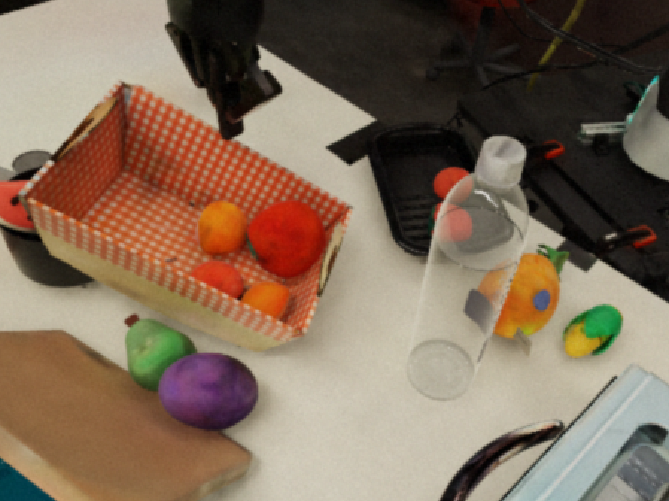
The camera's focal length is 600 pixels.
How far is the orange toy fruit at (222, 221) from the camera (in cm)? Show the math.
Actual span ≈ 5.5 cm
Opposite edges: (222, 201), (222, 254)
Span in the image = 254 − 201 = 53 px
Depth = focal length × actual span ÷ span in the image = 600 × 5.5 ÷ 53 = 62.3 cm
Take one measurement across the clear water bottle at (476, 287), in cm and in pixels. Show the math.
Actual span ≈ 7.1 cm
Opposite edges: (424, 275), (507, 295)
Span in the image = √((507 − 424)² + (295 − 275)²) = 85 px
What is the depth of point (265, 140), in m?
0.85
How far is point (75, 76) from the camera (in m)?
0.90
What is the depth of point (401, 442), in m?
0.58
